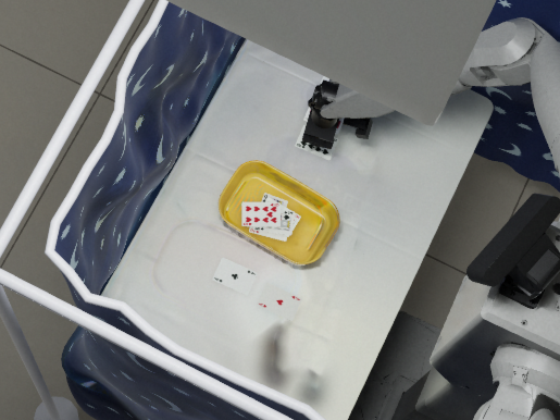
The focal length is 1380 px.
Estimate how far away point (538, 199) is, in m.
2.068
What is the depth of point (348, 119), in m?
2.987
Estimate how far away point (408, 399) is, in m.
3.288
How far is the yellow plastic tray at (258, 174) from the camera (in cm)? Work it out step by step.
Actual size ≈ 25.9 cm
Opposite edges: (228, 182), (329, 243)
Size in pixels = √((329 - 228)² + (243 - 182)²) = 118 px
Depth = focal length × actual size / size in pixels = 1380 × 25.9 / 118 = 302.9 cm
